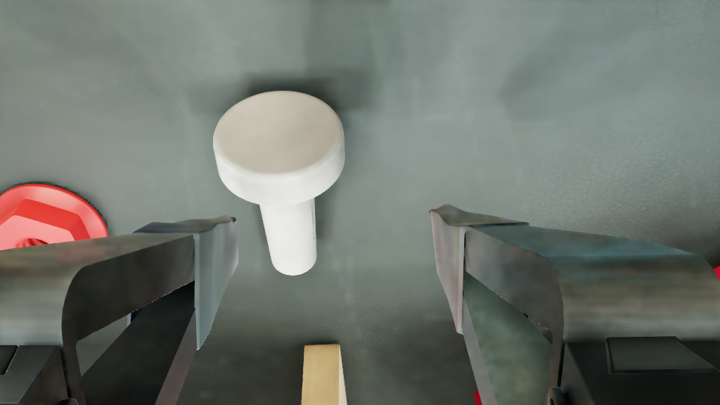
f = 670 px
the white bolt @ 294,131 → the point at 252,123 length (meters): 0.012
depth to the white bolt @ 294,131 (meters): 0.171
Euclidean the point at 660,297–the point at 487,165 (meters): 0.121
camera depth of the point at 140,309 (meters): 0.136
the point at 252,123 z distance from camera (meters): 0.172
the point at 526,377 depth estimate (meters): 0.118
